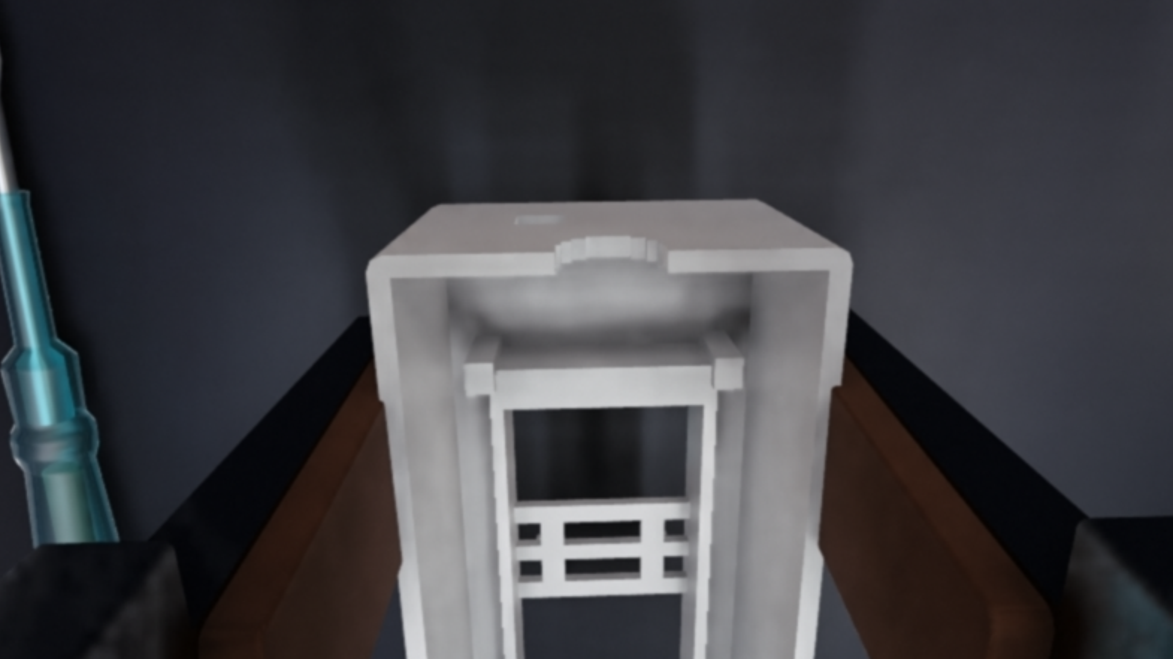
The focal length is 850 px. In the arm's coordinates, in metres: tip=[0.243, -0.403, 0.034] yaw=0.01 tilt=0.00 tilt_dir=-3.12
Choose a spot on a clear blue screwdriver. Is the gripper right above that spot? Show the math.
Clear blue screwdriver: at (32, 374)
Going straight down, the gripper lands at: (599, 282)
Gap right in the image ≈ -0.078 m
Gap up in the image ≈ -0.008 m
Image right, in the arm's axes = (cos(yaw), sin(yaw)) = (cos(0.01), sin(0.01)) = (1.000, 0.010)
Image up, in the arm's axes = (-sin(yaw), cos(yaw)) = (-0.010, 1.000)
Move = gap right × image right + gap up × image up = -0.078 × (1.000, 0.010) + (-0.008) × (-0.010, 1.000) = (-0.078, -0.009) m
New position = tip + move = (0.243, -0.403) + (-0.078, -0.009) = (0.165, -0.412) m
Distance to move = √((-0.078)² + (-0.009)²) = 0.079 m
Lined up (within 0.02 m)? 0.079 ≥ 0.02, so no
